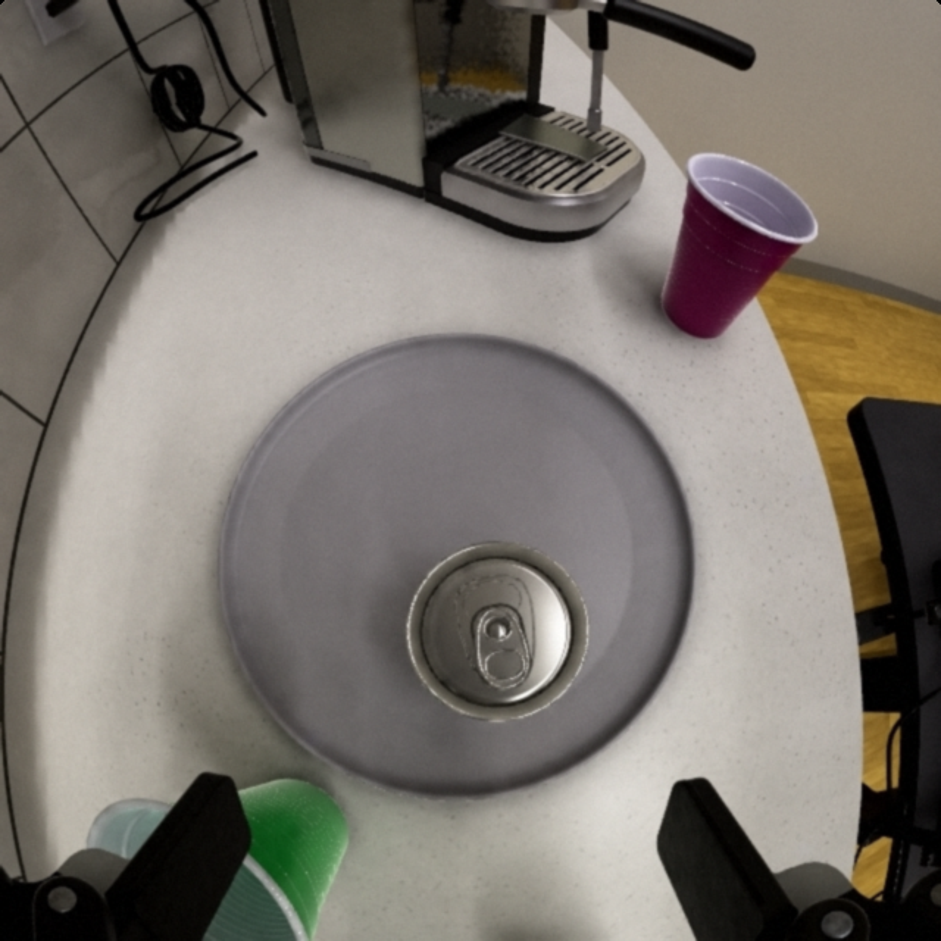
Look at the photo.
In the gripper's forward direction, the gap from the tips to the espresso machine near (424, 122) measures 0.232 meters.
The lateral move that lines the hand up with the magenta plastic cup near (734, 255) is 0.158 meters to the right.
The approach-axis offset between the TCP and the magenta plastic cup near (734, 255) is 0.145 meters.
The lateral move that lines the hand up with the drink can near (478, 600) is 0.006 meters to the right.
